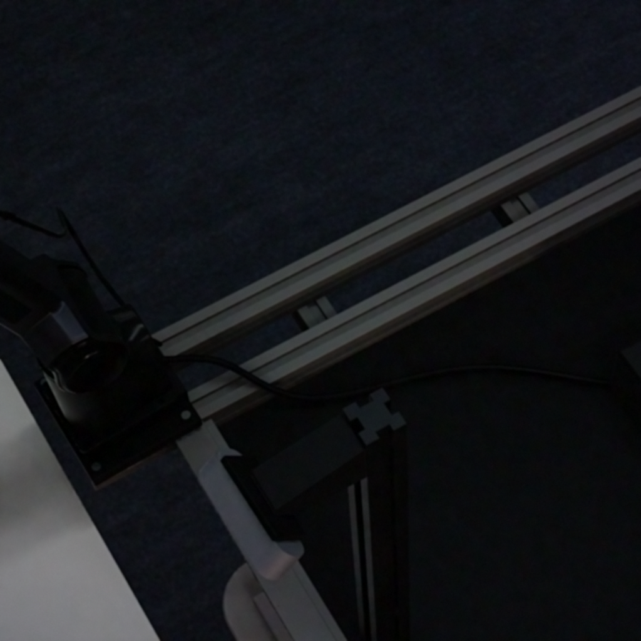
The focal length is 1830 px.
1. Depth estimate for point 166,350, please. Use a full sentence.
The distance between the camera and point 166,350 comes out to 1.62 meters.
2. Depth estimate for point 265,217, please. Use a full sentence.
The distance between the camera and point 265,217 comes out to 2.66 meters.
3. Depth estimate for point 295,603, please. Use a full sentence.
The distance between the camera and point 295,603 comes out to 1.50 meters.
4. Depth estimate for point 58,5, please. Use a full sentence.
The distance between the camera and point 58,5 comes out to 2.87 meters.
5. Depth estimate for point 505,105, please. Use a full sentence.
The distance between the camera and point 505,105 comes out to 2.74 meters.
